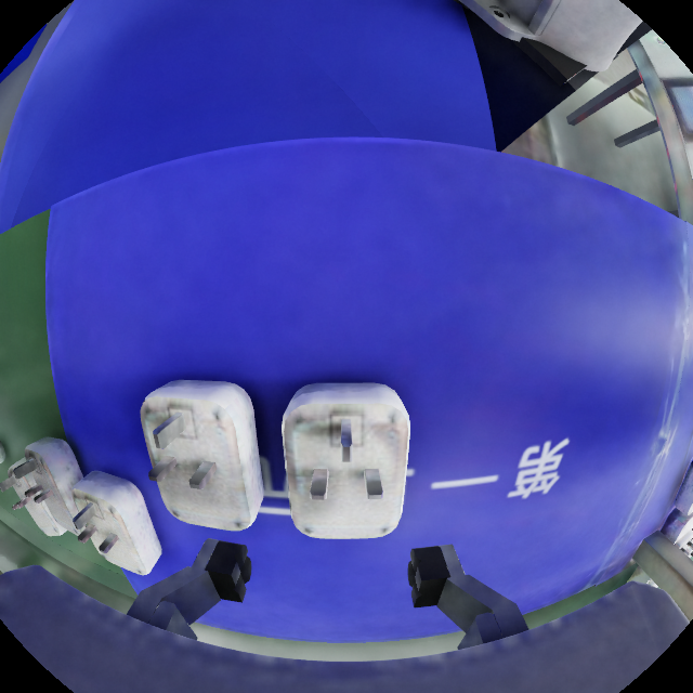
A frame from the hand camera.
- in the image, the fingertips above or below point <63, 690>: Above.
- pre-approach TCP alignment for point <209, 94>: 8.2 cm to the left and 22.9 cm up.
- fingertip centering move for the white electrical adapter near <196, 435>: 6.1 cm to the left and 3.1 cm up.
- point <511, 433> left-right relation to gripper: Right.
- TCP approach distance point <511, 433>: 7.0 cm.
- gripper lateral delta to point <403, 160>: 3.5 cm to the right.
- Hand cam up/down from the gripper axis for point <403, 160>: Up.
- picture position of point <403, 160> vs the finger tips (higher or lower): Higher.
